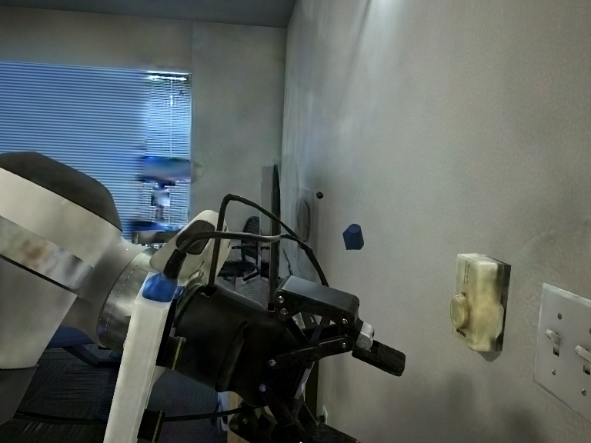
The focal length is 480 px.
Tell me the distance from the viewpoint to point column 495, row 360. No need to be exact.
Answer: About 0.63 m from the camera.
how much behind point column 30, row 311 is point column 518, row 150
No need to be exact.
Answer: Estimated 0.31 m.
Tell me the distance between the camera and point column 572, row 373. No need to be exact.
Answer: That's 0.48 m.
i need the depth for the thermostat dial at column 455, row 304
No need to be exact.
Answer: It's 0.64 m away.
